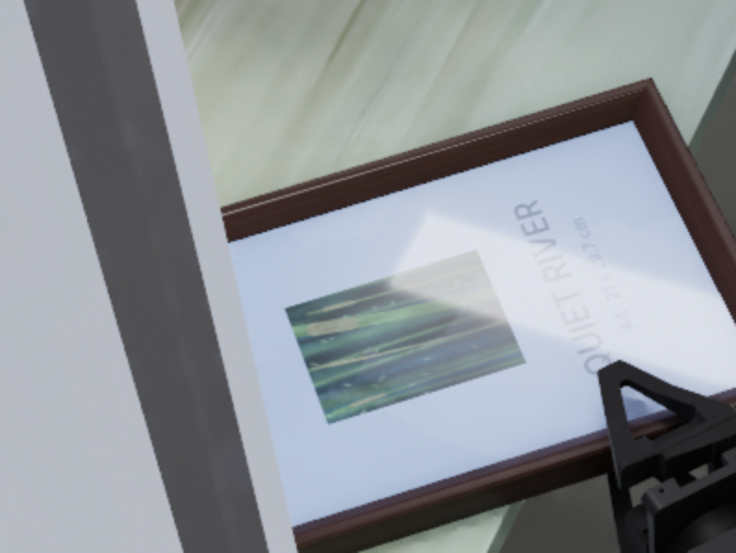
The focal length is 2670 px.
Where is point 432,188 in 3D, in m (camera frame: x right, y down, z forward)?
(0.036, -0.049, 1.484)

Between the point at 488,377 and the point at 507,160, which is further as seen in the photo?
the point at 507,160

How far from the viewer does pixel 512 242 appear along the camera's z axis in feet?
4.773

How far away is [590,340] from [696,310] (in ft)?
0.193

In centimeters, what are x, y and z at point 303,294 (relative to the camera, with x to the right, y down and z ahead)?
(-3.5, 1.0, 144.7)

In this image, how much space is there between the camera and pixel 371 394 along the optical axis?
1401mm

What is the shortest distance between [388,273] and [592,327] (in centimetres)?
11.7

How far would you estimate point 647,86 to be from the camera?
1501 millimetres

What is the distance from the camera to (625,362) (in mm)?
1363

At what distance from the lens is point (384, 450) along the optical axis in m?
1.378

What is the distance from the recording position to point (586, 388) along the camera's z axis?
138.9 cm

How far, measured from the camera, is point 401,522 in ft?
4.411

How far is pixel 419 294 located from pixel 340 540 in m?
0.163

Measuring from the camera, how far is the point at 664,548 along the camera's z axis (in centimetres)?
131.1

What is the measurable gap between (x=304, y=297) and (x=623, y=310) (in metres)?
0.172

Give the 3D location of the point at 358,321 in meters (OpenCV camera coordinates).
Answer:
(-0.005, 0.024, 1.431)

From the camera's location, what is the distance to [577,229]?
4.777 feet

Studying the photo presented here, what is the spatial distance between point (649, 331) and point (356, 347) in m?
0.155

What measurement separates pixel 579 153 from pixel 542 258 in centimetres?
7.7
